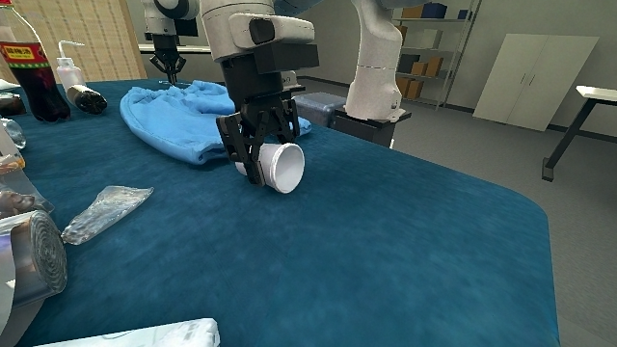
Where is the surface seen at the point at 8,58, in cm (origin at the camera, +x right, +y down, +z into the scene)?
(-59.4, -22.8, 46.5)

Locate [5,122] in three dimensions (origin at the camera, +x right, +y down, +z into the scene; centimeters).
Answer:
(-49.6, -8.3, 38.5)

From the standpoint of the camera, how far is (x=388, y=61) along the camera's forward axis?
626 millimetres

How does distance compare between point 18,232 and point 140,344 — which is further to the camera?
point 18,232

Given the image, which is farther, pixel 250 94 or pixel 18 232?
pixel 250 94

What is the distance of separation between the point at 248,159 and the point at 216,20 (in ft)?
0.521

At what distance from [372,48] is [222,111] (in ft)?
1.378

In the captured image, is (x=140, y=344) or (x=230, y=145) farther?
(x=230, y=145)

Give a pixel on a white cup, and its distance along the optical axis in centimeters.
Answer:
[285, 164], 38.8 centimeters

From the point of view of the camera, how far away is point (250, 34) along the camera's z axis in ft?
0.825

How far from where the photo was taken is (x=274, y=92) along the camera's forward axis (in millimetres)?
299

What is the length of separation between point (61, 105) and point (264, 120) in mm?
563

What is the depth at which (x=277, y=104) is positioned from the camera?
0.342 meters

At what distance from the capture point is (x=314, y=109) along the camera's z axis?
86.7 cm

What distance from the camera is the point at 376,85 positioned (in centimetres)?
65.3

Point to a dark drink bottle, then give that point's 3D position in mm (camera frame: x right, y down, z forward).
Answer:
(26, 64), at (-572, -222, 477)

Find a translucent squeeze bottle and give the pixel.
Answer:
(68,76)

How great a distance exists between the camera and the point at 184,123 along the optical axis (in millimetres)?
550

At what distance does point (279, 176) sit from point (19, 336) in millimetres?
292

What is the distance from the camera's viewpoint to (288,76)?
3.347 ft
